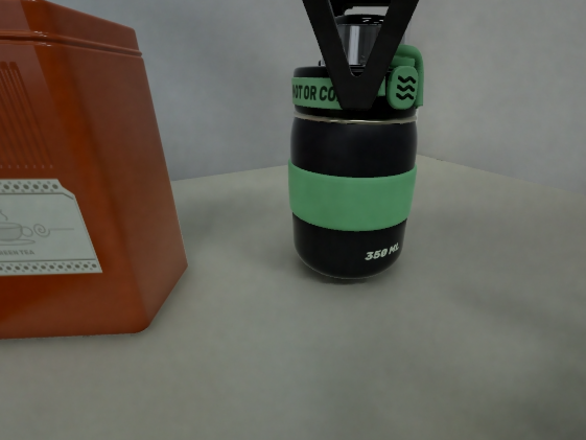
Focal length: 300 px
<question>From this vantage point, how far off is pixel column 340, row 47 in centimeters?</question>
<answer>12.7</answer>
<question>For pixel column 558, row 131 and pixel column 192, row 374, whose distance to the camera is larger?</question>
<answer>pixel column 558, row 131</answer>
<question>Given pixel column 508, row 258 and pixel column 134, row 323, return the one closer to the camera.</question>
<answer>pixel column 134, row 323</answer>
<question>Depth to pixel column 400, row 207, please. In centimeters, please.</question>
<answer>16.6</answer>
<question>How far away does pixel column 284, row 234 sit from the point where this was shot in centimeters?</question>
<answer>25.7</answer>
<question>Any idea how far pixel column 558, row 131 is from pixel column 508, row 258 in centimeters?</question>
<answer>25.5</answer>
